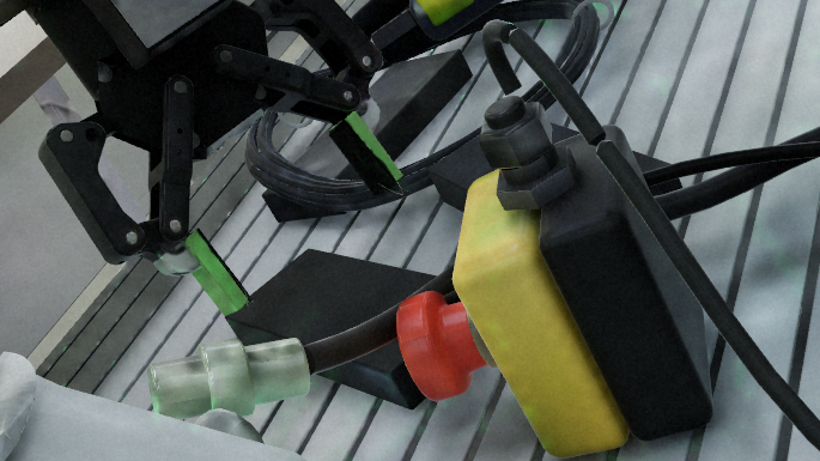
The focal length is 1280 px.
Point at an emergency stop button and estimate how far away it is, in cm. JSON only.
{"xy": [609, 315], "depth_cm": 40.2}
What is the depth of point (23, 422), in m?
0.318
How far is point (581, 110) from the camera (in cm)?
35.6
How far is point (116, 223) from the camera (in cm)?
52.0
